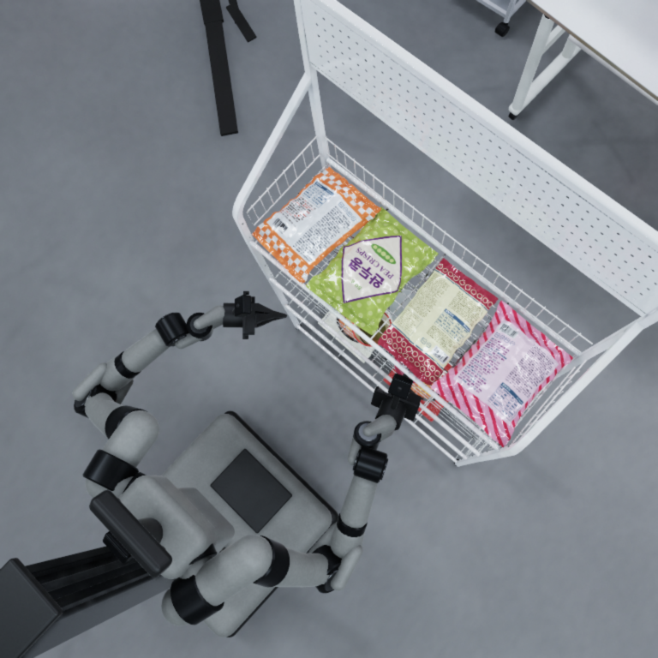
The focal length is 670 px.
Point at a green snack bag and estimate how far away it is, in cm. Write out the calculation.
Location: (353, 293)
Opposite edges: (338, 311), (406, 228)
Size in pixels = sqrt((406 - 338)**2 + (311 - 228)**2) = 107 px
Actual size ~ 21.8 cm
Depth = focal length * actual size / size in pixels = 670 * 21.8 / 107 = 136.5 cm
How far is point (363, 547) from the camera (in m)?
2.098
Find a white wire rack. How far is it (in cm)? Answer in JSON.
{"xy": [561, 171], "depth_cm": 85.5}
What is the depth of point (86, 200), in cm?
243.5
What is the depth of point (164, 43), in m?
2.552
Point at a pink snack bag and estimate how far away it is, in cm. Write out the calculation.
Location: (517, 372)
Opposite edges: (467, 416), (537, 329)
Size in pixels = sqrt((537 - 467)**2 + (416 - 329)**2) = 112 px
Actual size ~ 21.9 cm
Depth = focal length * actual size / size in pixels = 670 * 21.9 / 112 = 131.0 cm
